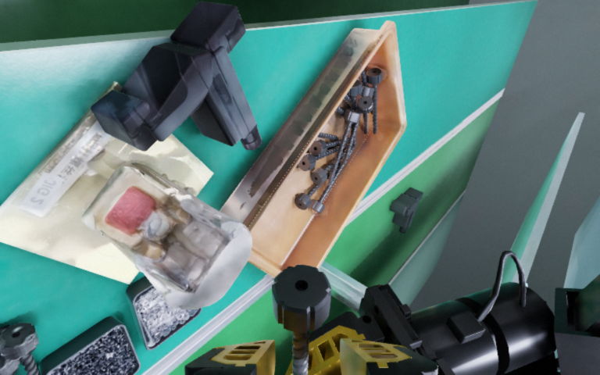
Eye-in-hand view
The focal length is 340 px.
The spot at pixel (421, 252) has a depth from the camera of 1.762 m.
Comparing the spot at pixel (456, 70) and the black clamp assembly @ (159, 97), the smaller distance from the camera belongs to the black clamp assembly @ (159, 97).
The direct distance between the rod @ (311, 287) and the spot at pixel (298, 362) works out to 0.059 m.
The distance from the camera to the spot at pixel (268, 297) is 0.653 m.
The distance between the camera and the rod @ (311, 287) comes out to 0.147 m.
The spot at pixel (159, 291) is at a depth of 0.235 m.
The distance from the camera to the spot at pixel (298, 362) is 0.179 m.
